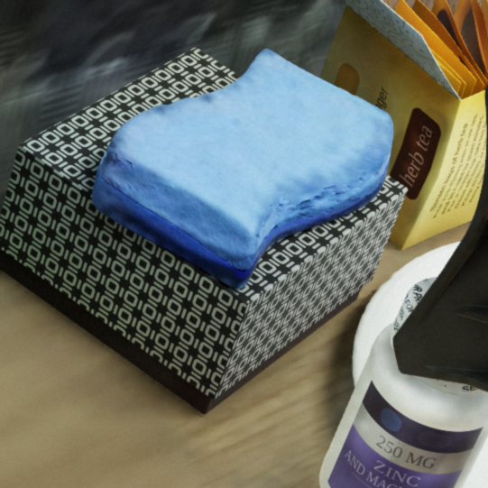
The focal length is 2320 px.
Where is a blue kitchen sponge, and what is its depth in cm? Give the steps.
Pixel: (271, 182)
Opposite edges: (148, 109), (340, 217)
Size in the image = √((340 - 148)² + (217 - 109)²) = 220 px
Physical size ≈ 8.1 cm
Distance from the camera = focal length × physical size / size in the image = 2320 × 8.1 / 220 = 85.4 cm
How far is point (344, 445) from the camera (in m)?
0.753
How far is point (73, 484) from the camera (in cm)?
81.0
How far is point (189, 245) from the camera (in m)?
0.817
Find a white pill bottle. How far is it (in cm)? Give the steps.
Pixel: (420, 439)
Opposite edges: (344, 412), (469, 474)
Size in the image = √((469 - 344)² + (474 - 412)²) = 140 px
Physical size ≈ 4.5 cm
Distance from the camera = focal length × physical size / size in the image = 2320 × 4.5 / 140 = 74.6 cm
